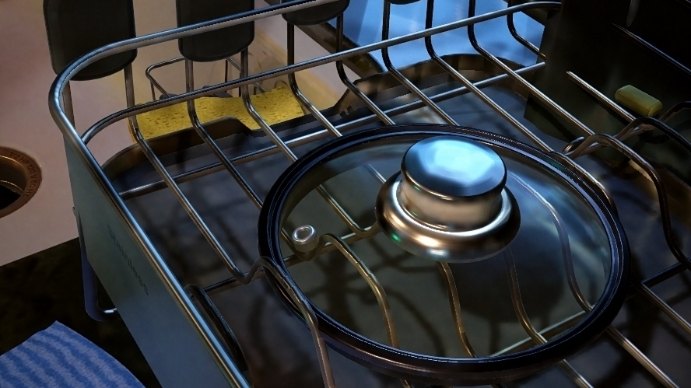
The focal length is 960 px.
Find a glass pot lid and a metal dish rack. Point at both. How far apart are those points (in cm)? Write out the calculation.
Glass pot lid: pixel (421, 299), depth ≈ 35.6 cm
Metal dish rack: pixel (689, 274), depth ≈ 49.3 cm
Difference across the image ≈ 14.1 cm
Depth difference = 49.3 - 35.6 = 13.7 cm
Straight-line distance = √(difference across the image² + depth difference²) = √(14.1² + 13.7²) = 19.7 cm
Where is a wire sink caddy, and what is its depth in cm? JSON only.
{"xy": [166, 93], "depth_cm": 72.7}
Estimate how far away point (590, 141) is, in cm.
46.7
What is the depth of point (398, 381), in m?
0.421
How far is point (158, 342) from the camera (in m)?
0.337
